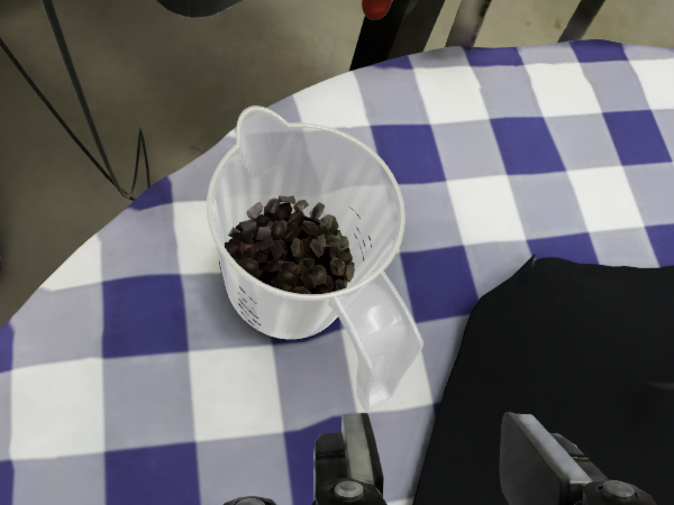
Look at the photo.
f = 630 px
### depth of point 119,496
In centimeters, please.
28.2 centimeters

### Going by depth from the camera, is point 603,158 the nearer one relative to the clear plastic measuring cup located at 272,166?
no

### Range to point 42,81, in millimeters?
1225 millimeters

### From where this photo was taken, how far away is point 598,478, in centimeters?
13.4 centimeters

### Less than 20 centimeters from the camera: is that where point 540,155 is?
no

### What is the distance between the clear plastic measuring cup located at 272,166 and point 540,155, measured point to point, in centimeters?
19.4 centimeters

